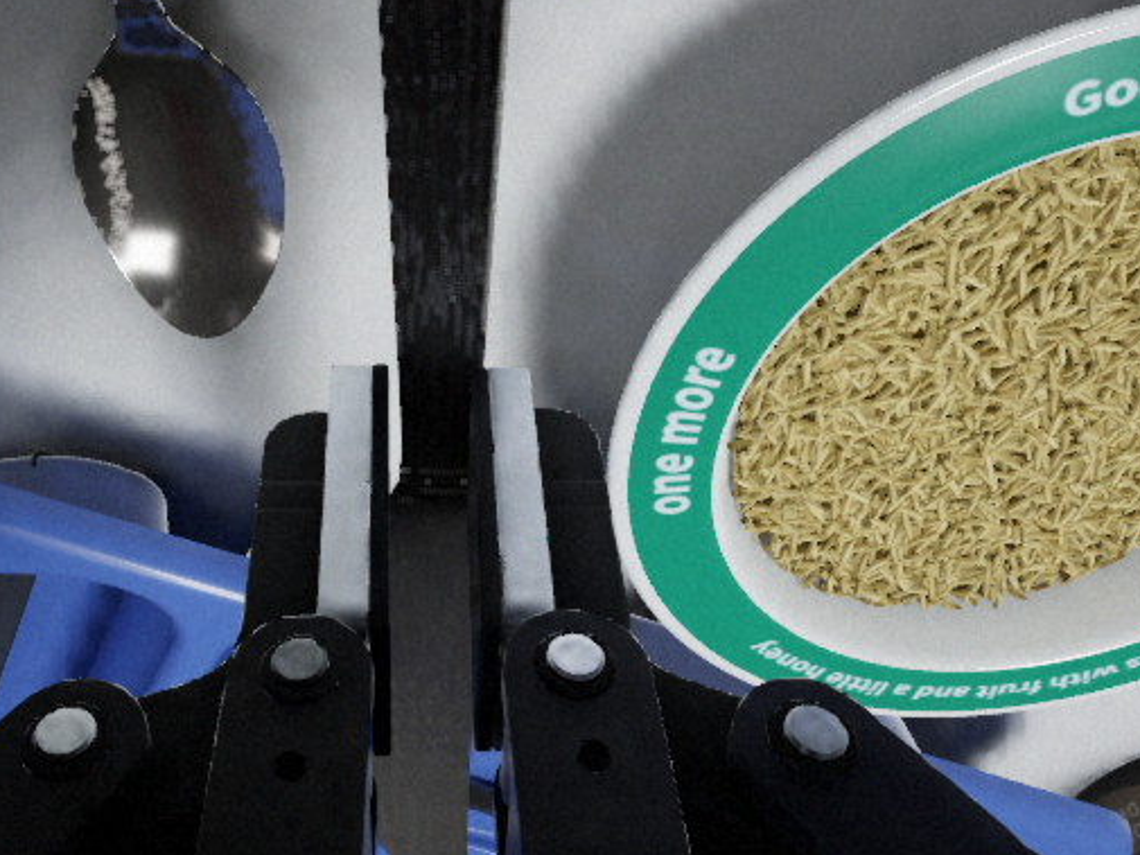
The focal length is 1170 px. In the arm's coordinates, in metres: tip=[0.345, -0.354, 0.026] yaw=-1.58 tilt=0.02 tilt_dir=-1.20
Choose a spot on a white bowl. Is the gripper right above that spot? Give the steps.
White bowl: pixel (1080, 657)
Spot straight below the gripper: (412, 73)
Gap right in the picture: about 0.141 m
Gap up in the picture: about -0.112 m
Picture right, in the arm's axes = (cos(yaw), sin(yaw)) = (cos(-1.58), sin(-1.58)) = (-0.009, -1.000)
Picture up, in the arm's axes = (-sin(yaw), cos(yaw)) = (1.000, -0.009)
Move = gap right * picture right + gap up * picture up = 0.141 * (-0.009, -1.000) + (-0.112) * (1.000, -0.009) = (-0.113, -0.140) m
Goal = tip + move = (0.345, -0.354) + (-0.113, -0.140) = (0.232, -0.494) m
Length of the move = sqrt((-0.113)^2 + (-0.140)^2) = 0.180 m
Lined up (within 0.02 m)? 0.180 >= 0.02, so no
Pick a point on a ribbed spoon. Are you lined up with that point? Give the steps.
Ribbed spoon: pixel (193, 231)
Spot straight below the gripper: (412, 73)
Gap right in the picture: about -0.044 m
Gap up in the picture: about -0.031 m
Picture right, in the arm's axes = (cos(yaw), sin(yaw)) = (cos(-1.58), sin(-1.58)) = (-0.009, -1.000)
Picture up, in the arm's axes = (-sin(yaw), cos(yaw)) = (1.000, -0.009)
Move = gap right * picture right + gap up * picture up = -0.044 * (-0.009, -1.000) + (-0.031) * (1.000, -0.009) = (-0.031, 0.044) m
Goal = tip + move = (0.345, -0.354) + (-0.031, 0.044) = (0.314, -0.310) m
Length of the move = sqrt((-0.031)^2 + 0.044^2) = 0.054 m
Lined up (within 0.02 m)? 0.054 >= 0.02, so no
